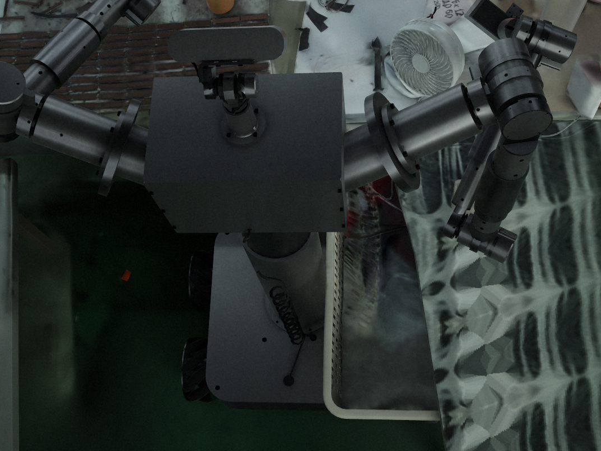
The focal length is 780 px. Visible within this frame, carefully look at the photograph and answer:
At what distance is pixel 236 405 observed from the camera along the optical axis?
2126 mm

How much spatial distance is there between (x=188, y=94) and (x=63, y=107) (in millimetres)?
207

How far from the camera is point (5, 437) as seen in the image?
1729 millimetres

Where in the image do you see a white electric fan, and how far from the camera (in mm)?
[427, 56], 1612 mm

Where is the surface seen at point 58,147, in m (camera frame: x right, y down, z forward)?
(-0.386, -0.124, 1.247)

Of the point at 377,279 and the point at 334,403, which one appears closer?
the point at 334,403

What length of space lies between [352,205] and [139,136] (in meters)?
0.75

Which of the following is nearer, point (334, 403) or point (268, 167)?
point (268, 167)

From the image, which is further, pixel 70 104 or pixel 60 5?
pixel 60 5

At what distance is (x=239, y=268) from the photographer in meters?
2.12

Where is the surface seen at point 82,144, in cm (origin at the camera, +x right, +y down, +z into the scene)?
(-34.6, -12.8, 123.9)

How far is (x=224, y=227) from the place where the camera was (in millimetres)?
1318

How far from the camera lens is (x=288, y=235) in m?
1.44

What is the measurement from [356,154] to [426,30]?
47.5 cm

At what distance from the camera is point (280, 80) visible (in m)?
1.19

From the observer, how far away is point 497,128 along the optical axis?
1.38 meters

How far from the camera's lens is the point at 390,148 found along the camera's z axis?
118.9 cm

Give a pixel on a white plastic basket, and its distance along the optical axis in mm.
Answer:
[329, 396], 1588 mm

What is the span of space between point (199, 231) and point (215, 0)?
0.73 m

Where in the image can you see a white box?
(585,92)
